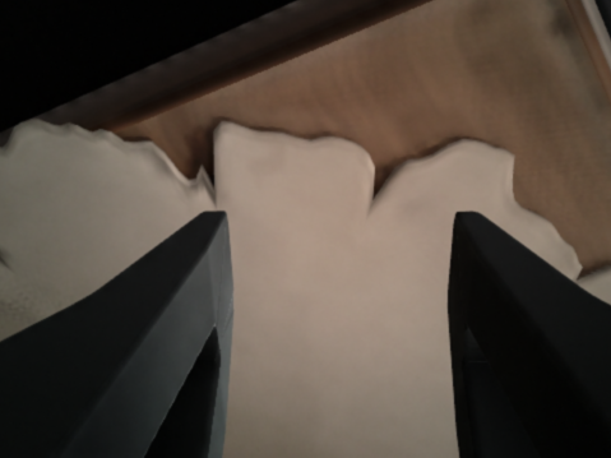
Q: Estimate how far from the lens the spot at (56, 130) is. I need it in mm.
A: 190 mm
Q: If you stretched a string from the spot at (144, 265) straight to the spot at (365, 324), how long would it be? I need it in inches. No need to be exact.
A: 5 in
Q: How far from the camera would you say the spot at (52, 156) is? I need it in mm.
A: 195 mm
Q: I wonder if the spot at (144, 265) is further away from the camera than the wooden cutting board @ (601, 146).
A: No
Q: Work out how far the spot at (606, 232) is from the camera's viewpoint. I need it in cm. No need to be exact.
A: 19 cm
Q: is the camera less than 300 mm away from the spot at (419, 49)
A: Yes
